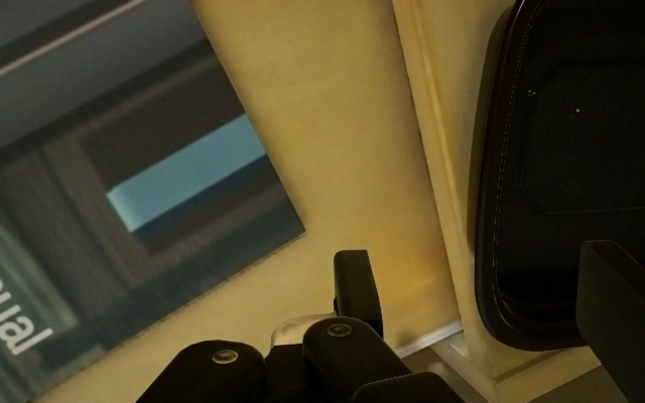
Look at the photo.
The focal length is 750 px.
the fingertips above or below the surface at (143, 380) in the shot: above
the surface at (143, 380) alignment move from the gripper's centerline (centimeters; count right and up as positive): (-10.7, -10.1)
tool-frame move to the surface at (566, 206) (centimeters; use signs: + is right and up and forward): (7.4, -3.2, 15.1)
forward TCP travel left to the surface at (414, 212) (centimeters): 17.1
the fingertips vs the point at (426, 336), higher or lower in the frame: higher
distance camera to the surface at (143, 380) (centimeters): 32.0
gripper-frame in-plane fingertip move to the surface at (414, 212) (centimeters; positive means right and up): (1.1, -4.2)
